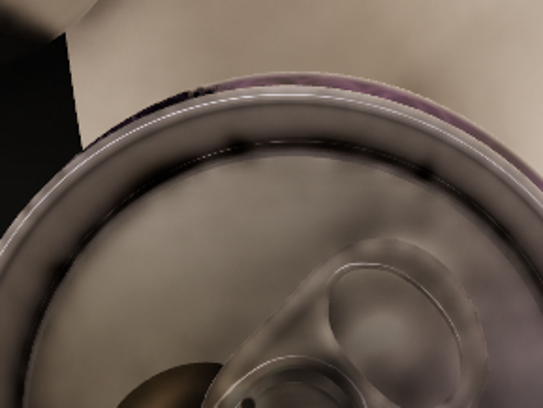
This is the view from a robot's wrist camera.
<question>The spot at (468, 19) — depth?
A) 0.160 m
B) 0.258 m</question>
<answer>B</answer>
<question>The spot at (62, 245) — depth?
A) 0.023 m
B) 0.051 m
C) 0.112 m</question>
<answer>C</answer>
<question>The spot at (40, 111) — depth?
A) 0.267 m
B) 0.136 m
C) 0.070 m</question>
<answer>A</answer>
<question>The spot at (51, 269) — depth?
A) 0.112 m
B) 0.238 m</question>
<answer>A</answer>
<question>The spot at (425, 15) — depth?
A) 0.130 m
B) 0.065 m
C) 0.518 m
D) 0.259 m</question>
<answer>D</answer>
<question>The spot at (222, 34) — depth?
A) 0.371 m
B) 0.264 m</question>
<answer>B</answer>
